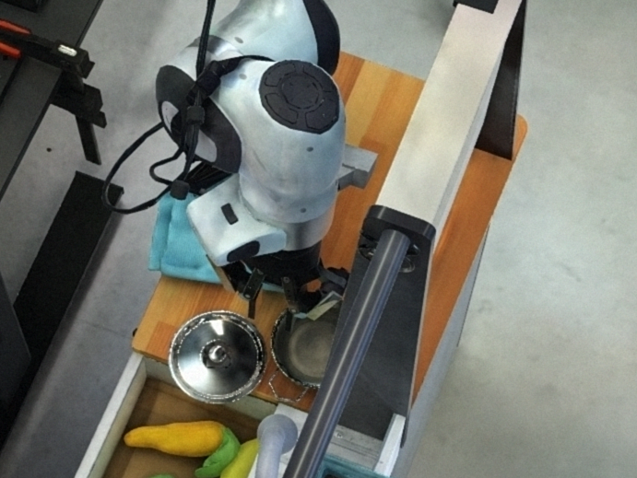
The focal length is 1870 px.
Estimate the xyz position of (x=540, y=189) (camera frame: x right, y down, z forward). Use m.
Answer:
(0.309, -0.069, 2.597)

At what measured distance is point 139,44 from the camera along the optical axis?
2.672 meters

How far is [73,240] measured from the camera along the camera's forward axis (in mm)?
2498

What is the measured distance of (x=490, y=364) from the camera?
2491 millimetres

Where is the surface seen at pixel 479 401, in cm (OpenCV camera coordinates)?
(21.4, 21.5, 247.0)

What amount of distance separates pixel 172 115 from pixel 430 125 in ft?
0.879

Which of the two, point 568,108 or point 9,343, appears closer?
point 9,343

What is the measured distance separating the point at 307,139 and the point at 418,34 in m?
1.169

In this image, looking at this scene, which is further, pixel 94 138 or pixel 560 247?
pixel 560 247

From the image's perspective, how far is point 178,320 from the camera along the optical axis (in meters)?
1.892

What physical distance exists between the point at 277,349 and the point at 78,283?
2.174ft

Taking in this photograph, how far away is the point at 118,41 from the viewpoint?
8.768 ft

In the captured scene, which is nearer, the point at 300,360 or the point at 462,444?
the point at 300,360

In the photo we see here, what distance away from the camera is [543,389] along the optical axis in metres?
2.479

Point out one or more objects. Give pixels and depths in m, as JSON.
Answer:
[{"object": "silver pot lid", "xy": [219, 340], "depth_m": 1.881}, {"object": "yellow squash", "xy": [224, 450], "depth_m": 1.892}]

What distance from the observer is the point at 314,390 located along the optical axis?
186.6 centimetres

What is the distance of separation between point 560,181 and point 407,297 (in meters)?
1.145

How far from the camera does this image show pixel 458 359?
2.492 metres
